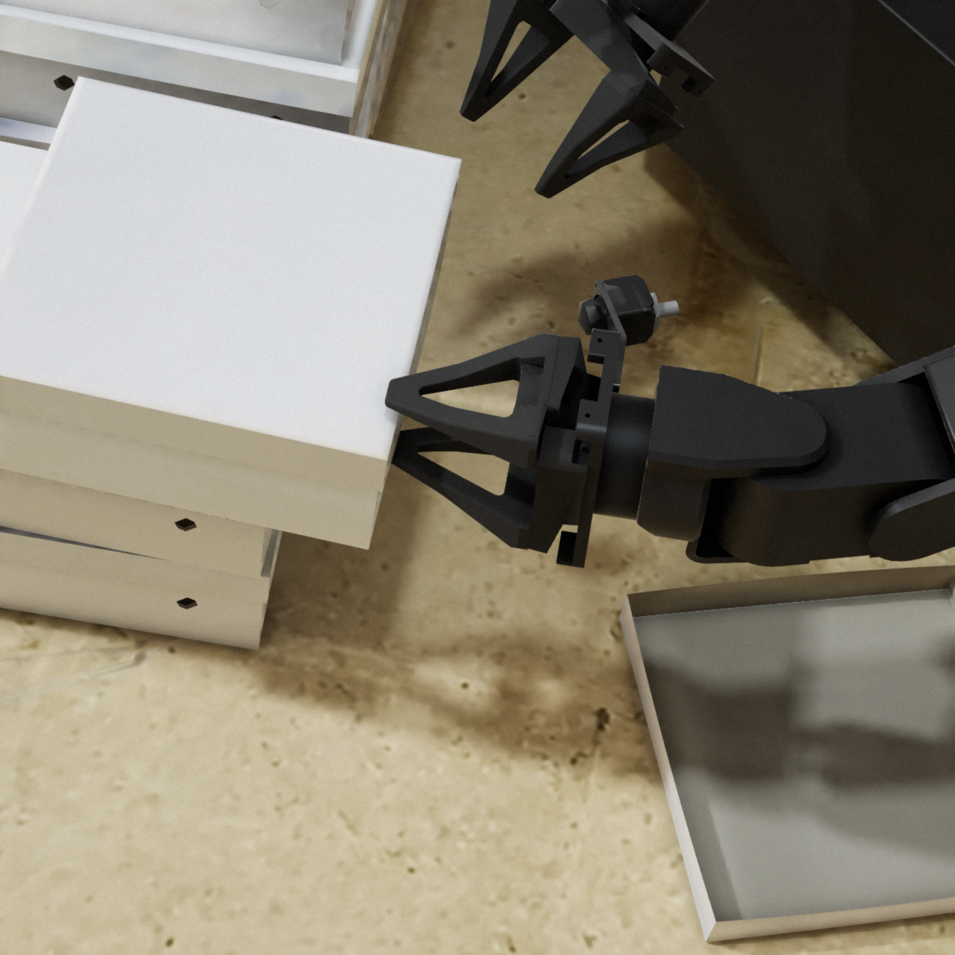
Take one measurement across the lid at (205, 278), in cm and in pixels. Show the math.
Actual size ≈ 20.2 cm
Edges: (12, 237), (427, 326)
Size in pixels = √((427 - 12)² + (326 - 237)²) = 424 px
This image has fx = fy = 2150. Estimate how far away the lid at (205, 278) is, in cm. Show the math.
Distance = focal length · actual size / size in pixels = 2150 · 20.2 / 424 = 102.4 cm
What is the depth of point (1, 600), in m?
1.16
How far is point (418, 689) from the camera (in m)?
1.17
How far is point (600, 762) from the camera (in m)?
1.16
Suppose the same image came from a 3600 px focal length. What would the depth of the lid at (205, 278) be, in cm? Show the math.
Distance = focal length · actual size / size in pixels = 3600 · 20.2 / 424 = 171.5 cm
